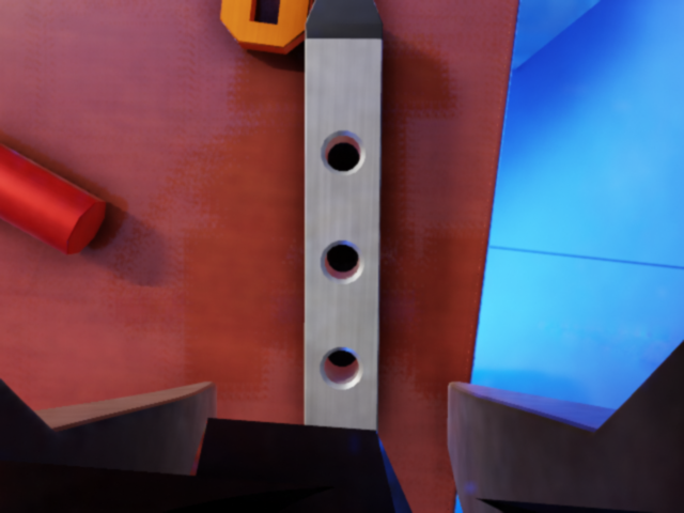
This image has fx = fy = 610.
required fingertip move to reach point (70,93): left 55 mm, up 63 mm, forward 14 mm
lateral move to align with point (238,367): left 21 mm
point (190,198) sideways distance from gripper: left 30 mm
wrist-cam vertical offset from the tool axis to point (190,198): up 41 mm
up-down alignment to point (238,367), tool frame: up 5 mm
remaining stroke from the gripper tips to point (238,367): 13 mm
